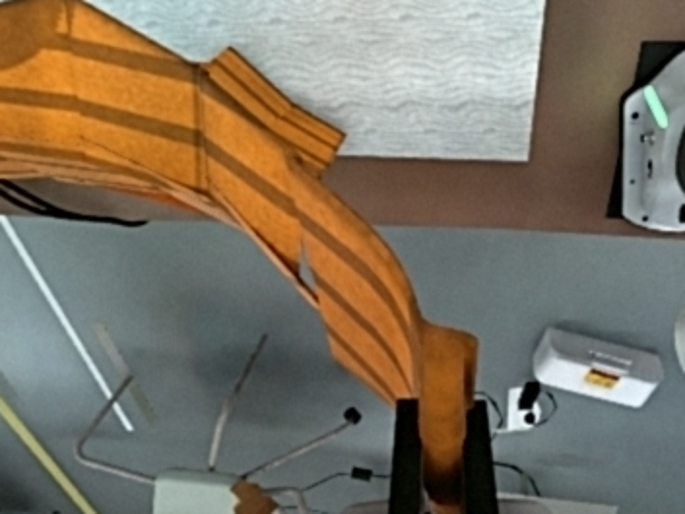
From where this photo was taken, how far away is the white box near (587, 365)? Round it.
1.52 meters
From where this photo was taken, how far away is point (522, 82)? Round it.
0.54 meters
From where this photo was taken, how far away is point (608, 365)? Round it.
1.50 meters
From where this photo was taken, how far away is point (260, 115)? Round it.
0.58 meters
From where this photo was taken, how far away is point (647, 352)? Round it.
1.57 meters
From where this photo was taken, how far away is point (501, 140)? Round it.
0.57 meters
